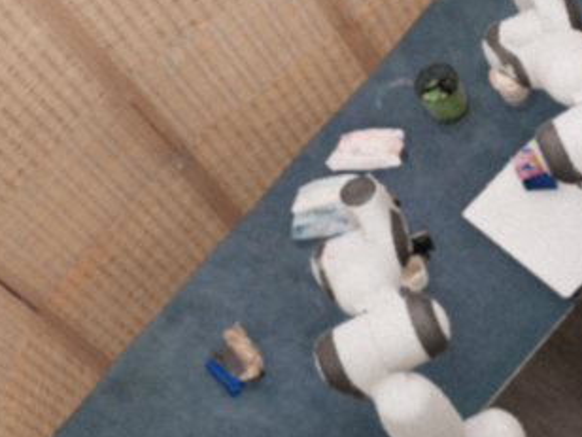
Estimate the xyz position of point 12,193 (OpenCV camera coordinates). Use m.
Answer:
(-0.607, -0.053, 3.535)

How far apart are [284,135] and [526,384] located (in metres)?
0.838

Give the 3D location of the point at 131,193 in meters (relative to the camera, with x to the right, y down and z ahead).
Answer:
(-0.376, -0.058, 3.828)

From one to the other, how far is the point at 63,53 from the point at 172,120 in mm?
429

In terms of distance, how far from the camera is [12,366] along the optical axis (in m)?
3.720

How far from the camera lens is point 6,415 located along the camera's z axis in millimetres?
3690

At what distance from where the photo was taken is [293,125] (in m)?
3.987

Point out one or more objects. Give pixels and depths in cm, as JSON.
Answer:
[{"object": "green pen holder", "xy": [450, 112], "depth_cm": 343.4}]

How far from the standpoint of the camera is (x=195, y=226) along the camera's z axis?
13.395 feet

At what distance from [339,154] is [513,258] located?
0.454 m

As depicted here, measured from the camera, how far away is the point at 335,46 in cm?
381.7

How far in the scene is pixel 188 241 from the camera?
4.097 meters

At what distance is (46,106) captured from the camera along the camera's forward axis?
3.456 m

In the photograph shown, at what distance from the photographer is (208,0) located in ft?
11.485

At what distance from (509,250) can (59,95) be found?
3.291 feet
